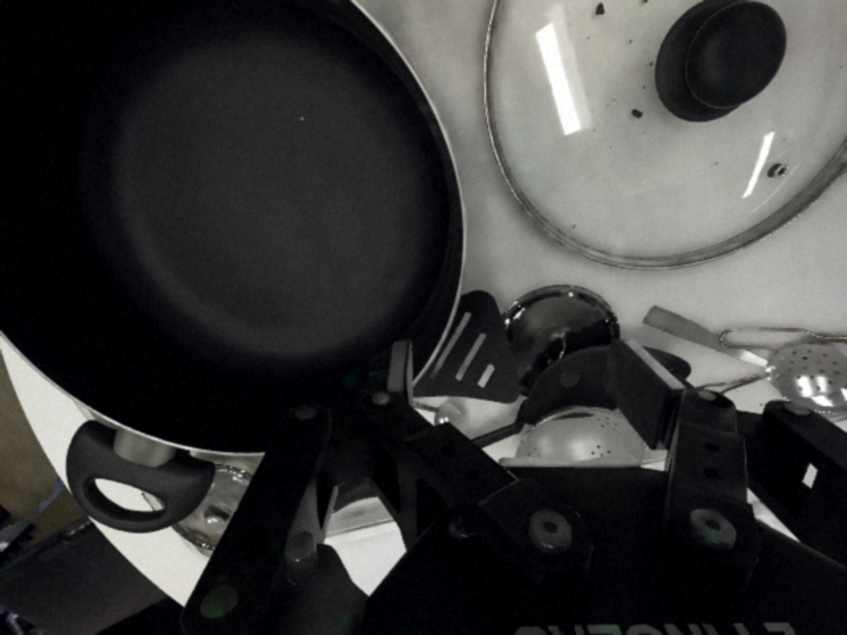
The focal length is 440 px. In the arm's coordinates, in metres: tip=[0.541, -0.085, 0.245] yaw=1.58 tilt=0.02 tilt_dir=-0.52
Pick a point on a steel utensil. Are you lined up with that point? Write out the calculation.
Steel utensil: at (680, 327)
Spot straight below the gripper: (468, 252)
Error right in the image ≈ 0.161 m
Error up in the image ≈ -0.058 m
Image right, in the arm's axes = (cos(yaw), sin(yaw)) = (cos(1.58), sin(1.58)) = (-0.009, 1.000)
Image up, in the arm's axes = (-sin(yaw), cos(yaw)) = (-1.000, -0.009)
Move = error right · image right + error up · image up = 0.161 · (-0.009, 1.000) + (-0.058) · (-1.000, -0.009) = (0.057, 0.162) m
New position = tip + move = (0.541, -0.085) + (0.057, 0.162) = (0.598, 0.077) m
Distance to move = √(0.057² + 0.162²) = 0.172 m
Lined up (within 0.02 m)? 0.172 ≥ 0.02, so no
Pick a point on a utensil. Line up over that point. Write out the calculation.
Utensil: at (504, 382)
Spot straight below the gripper: (468, 252)
Error right in the image ≈ 0.021 m
Error up in the image ≈ -0.076 m
Image right, in the arm's axes = (cos(yaw), sin(yaw)) = (cos(1.58), sin(1.58)) = (-0.009, 1.000)
Image up, in the arm's axes = (-sin(yaw), cos(yaw)) = (-1.000, -0.009)
Move = error right · image right + error up · image up = 0.021 · (-0.009, 1.000) + (-0.076) · (-1.000, -0.009) = (0.076, 0.022) m
New position = tip + move = (0.541, -0.085) + (0.076, 0.022) = (0.617, -0.063) m
Distance to move = √(0.076² + 0.022²) = 0.079 m
Lined up already (within 0.02 m)? 0.079 ≥ 0.02, so no
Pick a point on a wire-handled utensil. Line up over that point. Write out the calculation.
Wire-handled utensil: at (806, 384)
Spot straight below the gripper: (468, 252)
Error right in the image ≈ 0.265 m
Error up in the image ≈ -0.105 m
Image right, in the arm's axes = (cos(yaw), sin(yaw)) = (cos(1.58), sin(1.58)) = (-0.009, 1.000)
Image up, in the arm's axes = (-sin(yaw), cos(yaw)) = (-1.000, -0.009)
Move = error right · image right + error up · image up = 0.265 · (-0.009, 1.000) + (-0.105) · (-1.000, -0.009) = (0.103, 0.266) m
New position = tip + move = (0.541, -0.085) + (0.103, 0.266) = (0.644, 0.181) m
Distance to move = √(0.103² + 0.266²) = 0.285 m
Lined up already (within 0.02 m)? 0.285 ≥ 0.02, so no
